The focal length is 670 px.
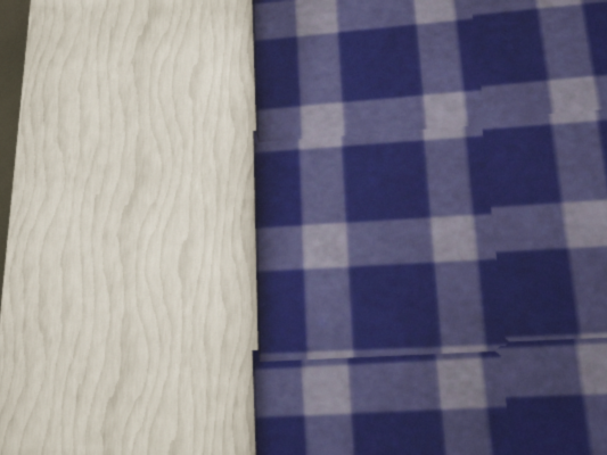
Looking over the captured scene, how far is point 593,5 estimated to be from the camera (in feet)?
0.733

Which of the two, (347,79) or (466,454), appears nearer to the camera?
(466,454)

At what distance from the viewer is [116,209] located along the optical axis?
22.9 cm

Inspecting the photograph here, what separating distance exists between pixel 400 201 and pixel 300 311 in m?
0.047

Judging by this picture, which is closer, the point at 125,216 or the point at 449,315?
the point at 449,315

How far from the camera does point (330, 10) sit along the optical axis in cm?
23.3

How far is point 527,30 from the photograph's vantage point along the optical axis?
8.81 inches

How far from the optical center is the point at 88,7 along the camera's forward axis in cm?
24.8

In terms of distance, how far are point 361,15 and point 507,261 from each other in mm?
97

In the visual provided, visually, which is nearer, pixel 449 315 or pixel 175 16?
pixel 449 315

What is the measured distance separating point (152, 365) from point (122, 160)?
72mm

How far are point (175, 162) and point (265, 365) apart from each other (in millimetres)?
77

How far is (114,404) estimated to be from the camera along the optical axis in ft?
0.701

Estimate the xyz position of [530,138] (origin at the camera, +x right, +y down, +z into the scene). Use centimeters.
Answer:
(7.2, -2.9, 21.5)

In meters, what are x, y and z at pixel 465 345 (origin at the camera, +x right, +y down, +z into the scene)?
(0.049, 0.035, 0.203)

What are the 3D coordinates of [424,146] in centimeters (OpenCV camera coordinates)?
(3.9, -2.6, 21.8)

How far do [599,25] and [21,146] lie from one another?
0.664ft

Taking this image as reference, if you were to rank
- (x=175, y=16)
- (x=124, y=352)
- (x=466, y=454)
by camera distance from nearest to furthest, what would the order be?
(x=466, y=454), (x=124, y=352), (x=175, y=16)

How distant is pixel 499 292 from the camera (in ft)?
0.674

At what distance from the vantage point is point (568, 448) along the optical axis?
0.194 metres

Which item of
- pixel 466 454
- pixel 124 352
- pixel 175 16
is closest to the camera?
pixel 466 454

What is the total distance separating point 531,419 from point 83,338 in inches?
5.60

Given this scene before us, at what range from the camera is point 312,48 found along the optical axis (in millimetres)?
230
